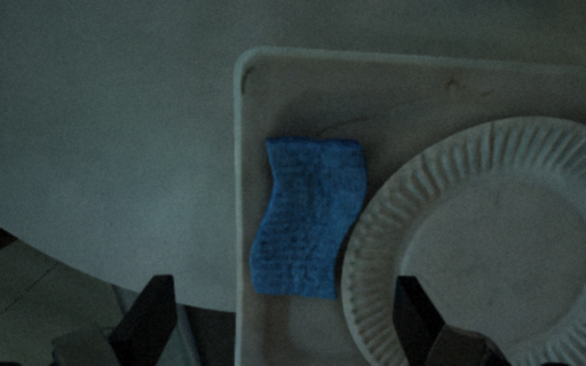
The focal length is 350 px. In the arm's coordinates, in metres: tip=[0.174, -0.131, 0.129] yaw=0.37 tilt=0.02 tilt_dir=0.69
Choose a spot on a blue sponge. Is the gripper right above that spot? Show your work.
Blue sponge: pixel (282, 243)
Spot straight below the gripper: (285, 208)
Error right in the image: about -0.003 m
Error up in the image: about -0.025 m
Image right, in the arm's axes = (cos(yaw), sin(yaw)) = (cos(0.37), sin(0.37)) = (0.932, 0.362)
Image up, in the arm's axes = (-sin(yaw), cos(yaw)) = (-0.362, 0.932)
Move = error right * image right + error up * image up = -0.003 * (0.932, 0.362) + (-0.025) * (-0.362, 0.932) = (0.006, -0.024) m
Target = tip + move = (0.174, -0.131) + (0.006, -0.024) = (0.180, -0.155) m
Length of the move = sqrt(0.006^2 + (-0.024)^2) = 0.025 m
Lined up (within 0.02 m)? 0.025 >= 0.02, so no
